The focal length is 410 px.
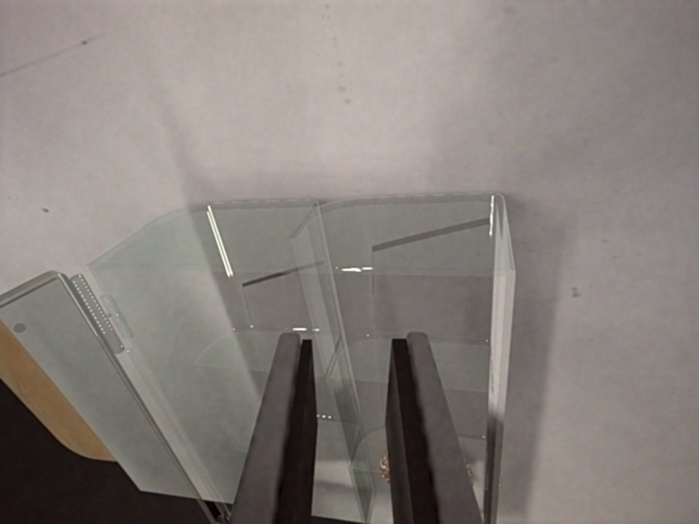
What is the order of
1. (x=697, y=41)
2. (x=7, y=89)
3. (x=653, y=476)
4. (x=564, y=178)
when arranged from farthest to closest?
(x=653, y=476)
(x=7, y=89)
(x=564, y=178)
(x=697, y=41)

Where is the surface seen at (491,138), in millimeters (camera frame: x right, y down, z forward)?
(41, -35, 118)

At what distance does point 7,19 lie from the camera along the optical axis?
0.443ft

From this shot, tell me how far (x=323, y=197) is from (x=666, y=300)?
11.6 centimetres

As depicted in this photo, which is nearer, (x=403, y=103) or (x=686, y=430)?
(x=403, y=103)

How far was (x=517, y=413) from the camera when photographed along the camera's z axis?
0.569ft

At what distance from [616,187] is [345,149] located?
80mm

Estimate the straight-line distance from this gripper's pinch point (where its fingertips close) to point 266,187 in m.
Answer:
0.082

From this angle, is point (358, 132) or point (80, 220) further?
point (80, 220)

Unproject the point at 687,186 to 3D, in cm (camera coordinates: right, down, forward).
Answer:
(9.2, -2.1, 11.2)

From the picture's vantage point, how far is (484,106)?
11.4cm

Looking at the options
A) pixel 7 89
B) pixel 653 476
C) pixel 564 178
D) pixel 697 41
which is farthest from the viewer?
pixel 653 476

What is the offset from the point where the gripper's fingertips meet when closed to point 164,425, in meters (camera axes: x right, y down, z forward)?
(-0.116, 0.075, 0.164)

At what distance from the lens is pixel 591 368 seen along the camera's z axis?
0.498 feet

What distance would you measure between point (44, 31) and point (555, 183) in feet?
0.557

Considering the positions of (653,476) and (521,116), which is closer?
(521,116)

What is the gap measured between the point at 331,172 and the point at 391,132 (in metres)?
0.024

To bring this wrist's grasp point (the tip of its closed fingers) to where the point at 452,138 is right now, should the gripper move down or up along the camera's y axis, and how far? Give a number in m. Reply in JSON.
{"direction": "up", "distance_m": 0.063}

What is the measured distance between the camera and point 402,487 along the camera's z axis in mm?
66

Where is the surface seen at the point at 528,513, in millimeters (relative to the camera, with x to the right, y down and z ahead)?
(90, 127, 207)

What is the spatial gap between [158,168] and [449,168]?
10.5 cm

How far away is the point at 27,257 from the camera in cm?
20.0

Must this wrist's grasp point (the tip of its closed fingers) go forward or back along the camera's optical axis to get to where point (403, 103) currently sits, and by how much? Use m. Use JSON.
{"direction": "forward", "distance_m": 0.028}

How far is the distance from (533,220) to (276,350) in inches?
3.61

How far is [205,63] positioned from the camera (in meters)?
0.127

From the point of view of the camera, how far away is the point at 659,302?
0.432ft

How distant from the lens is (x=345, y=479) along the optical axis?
234mm
